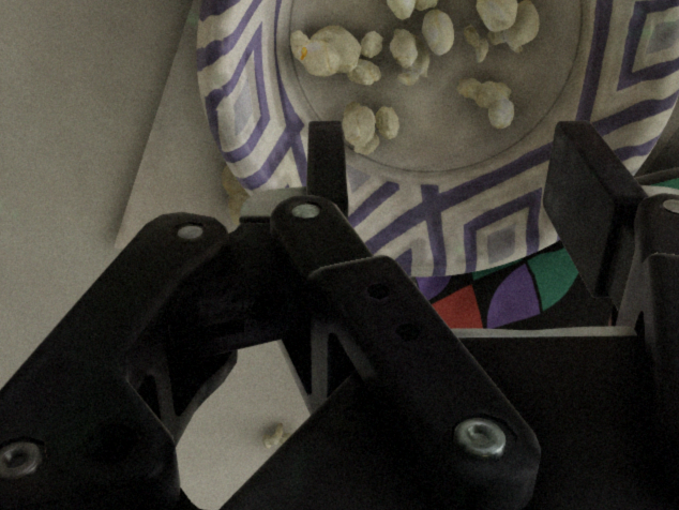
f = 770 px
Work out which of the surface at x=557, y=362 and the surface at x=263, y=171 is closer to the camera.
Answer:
surface at x=557, y=362
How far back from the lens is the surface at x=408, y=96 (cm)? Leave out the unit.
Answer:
27.3
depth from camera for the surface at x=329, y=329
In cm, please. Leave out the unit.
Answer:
10.4
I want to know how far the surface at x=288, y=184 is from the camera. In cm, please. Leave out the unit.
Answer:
25.6
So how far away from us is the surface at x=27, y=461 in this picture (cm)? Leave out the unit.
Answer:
8.1
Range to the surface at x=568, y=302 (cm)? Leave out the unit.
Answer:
27.6
